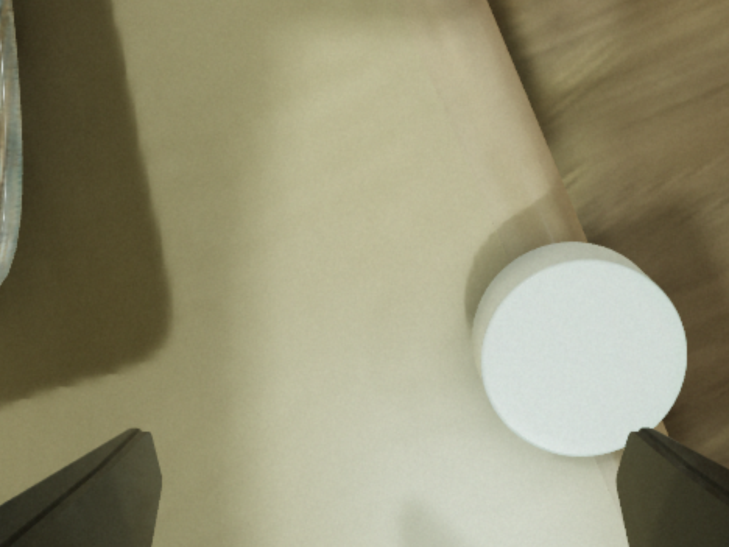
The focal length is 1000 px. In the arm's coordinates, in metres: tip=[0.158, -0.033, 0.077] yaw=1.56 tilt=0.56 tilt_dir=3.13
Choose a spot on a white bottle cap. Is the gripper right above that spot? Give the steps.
White bottle cap: pixel (586, 321)
Spot straight below the gripper: (380, 266)
Error right in the picture ≈ 0.043 m
Error up in the picture ≈ -0.008 m
Picture right, in the arm's axes = (cos(yaw), sin(yaw)) = (cos(1.56), sin(1.56)) = (0.011, 1.000)
Picture up, in the arm's axes = (-sin(yaw), cos(yaw)) = (-1.000, 0.011)
Move = error right * picture right + error up * picture up = 0.043 * (0.011, 1.000) + (-0.008) * (-1.000, 0.011) = (0.008, 0.043) m
New position = tip + move = (0.158, -0.033) + (0.008, 0.043) = (0.166, 0.010) m
Length of the move = sqrt(0.008^2 + 0.043^2) = 0.044 m
Lined up (within 0.02 m)? 0.044 >= 0.02, so no
